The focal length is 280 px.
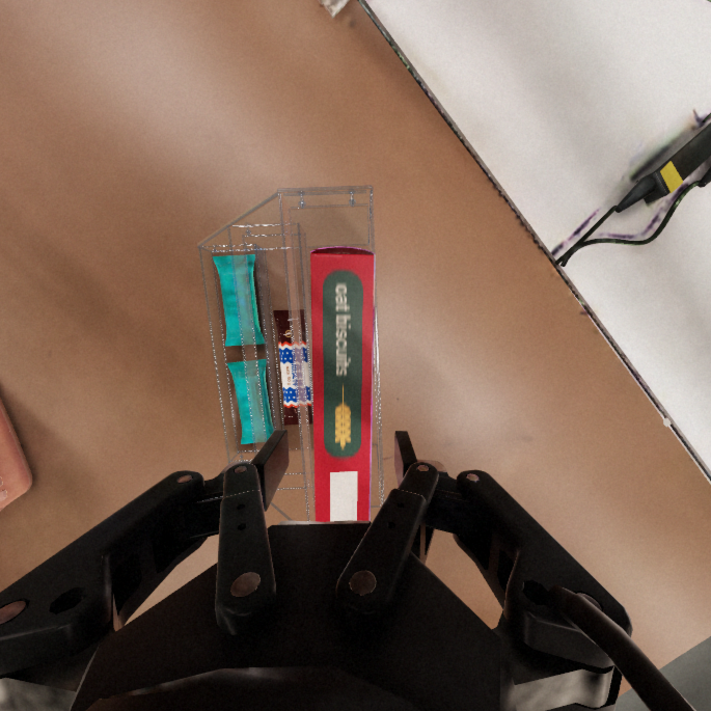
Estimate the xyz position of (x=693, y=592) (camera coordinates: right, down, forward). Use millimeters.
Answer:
(615, 428, 457)

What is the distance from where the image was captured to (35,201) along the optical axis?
405mm

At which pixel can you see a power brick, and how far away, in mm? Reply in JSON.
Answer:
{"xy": [665, 170], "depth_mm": 341}

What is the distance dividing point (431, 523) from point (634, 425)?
526 millimetres

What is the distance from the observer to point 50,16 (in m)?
0.372

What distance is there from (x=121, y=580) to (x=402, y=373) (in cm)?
36.4

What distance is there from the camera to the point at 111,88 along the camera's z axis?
38.1 cm

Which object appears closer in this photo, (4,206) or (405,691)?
(405,691)

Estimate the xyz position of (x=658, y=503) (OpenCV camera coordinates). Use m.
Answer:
(0.517, 0.252, 0.435)

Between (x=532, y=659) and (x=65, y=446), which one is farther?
(x=65, y=446)

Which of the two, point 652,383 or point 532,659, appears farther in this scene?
point 652,383

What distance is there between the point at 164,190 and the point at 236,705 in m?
0.510

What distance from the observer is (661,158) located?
366 mm

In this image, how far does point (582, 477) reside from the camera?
1.423 feet

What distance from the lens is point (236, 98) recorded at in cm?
37.6

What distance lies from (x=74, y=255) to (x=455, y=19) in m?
0.595

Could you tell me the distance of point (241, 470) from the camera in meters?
0.112

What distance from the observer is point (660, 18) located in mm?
343
